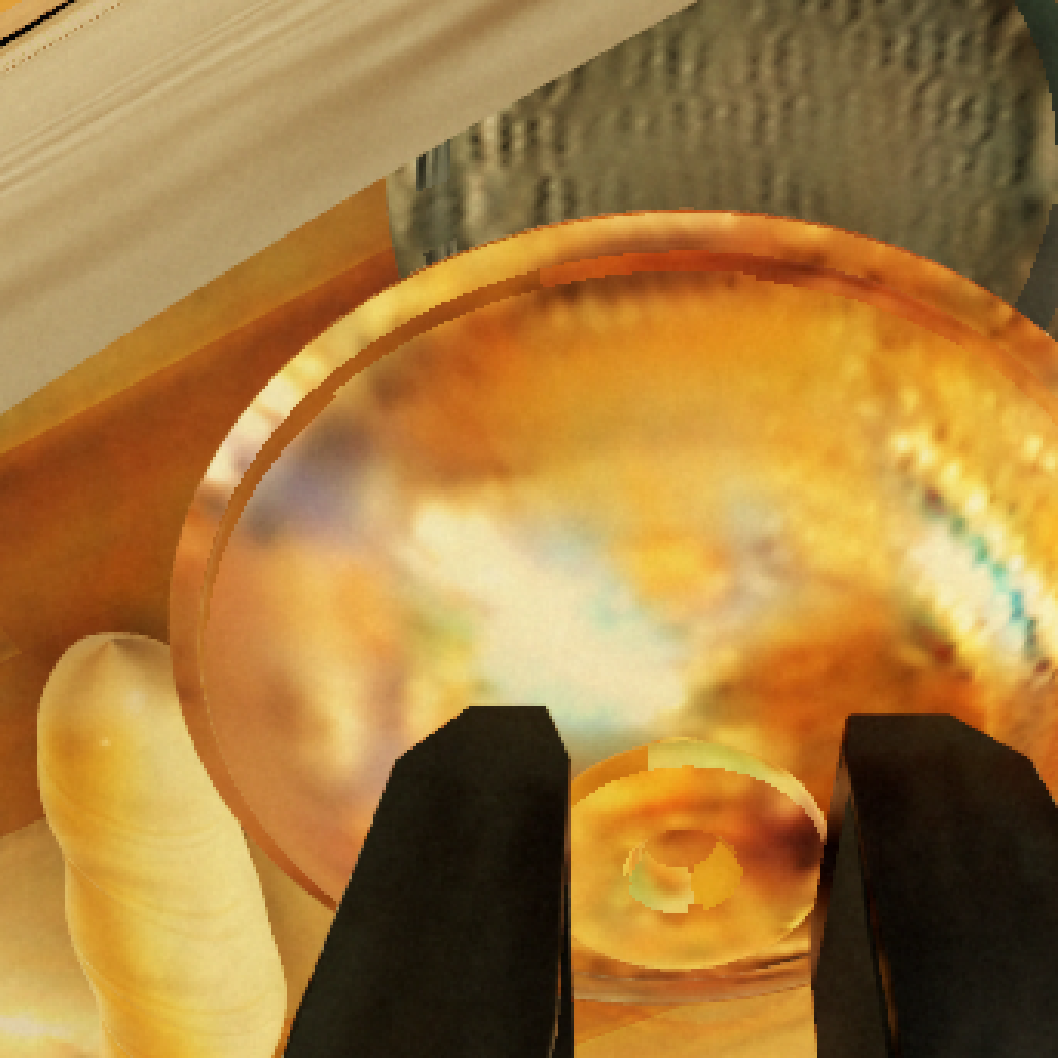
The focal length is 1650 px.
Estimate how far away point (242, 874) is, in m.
0.280
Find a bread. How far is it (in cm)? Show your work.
Location: (205, 1016)
Opposite edges: (65, 899), (249, 855)
Size in pixels = sqrt((249 - 65)^2 + (899 - 855)^2) = 189 px
Physical size: about 3.1 cm
Distance from the camera = focal length * physical size / size in pixels = 1650 * 3.1 / 189 = 27.1 cm
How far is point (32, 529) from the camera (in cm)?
26.2
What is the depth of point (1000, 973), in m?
0.094
